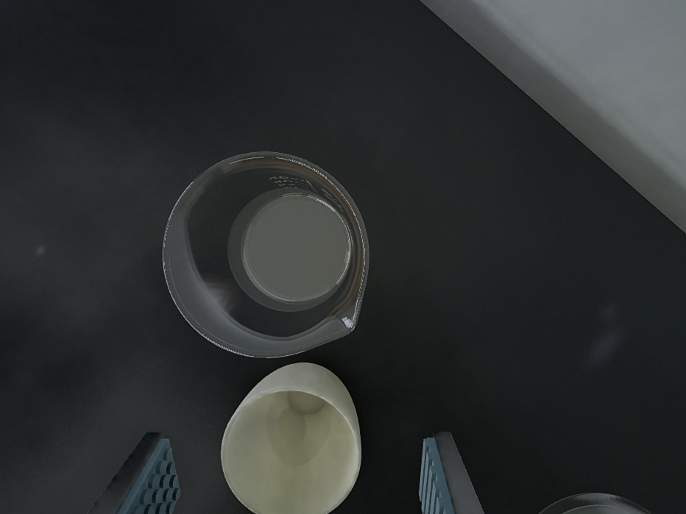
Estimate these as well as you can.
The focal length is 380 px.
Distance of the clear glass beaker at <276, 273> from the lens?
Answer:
13.3cm
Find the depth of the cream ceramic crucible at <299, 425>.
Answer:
15.4cm
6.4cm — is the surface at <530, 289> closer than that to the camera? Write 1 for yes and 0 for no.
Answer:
0
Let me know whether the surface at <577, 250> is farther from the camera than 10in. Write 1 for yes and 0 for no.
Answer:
0
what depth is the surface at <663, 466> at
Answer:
15.7cm
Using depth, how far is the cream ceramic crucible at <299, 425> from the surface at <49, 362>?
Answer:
10.8cm
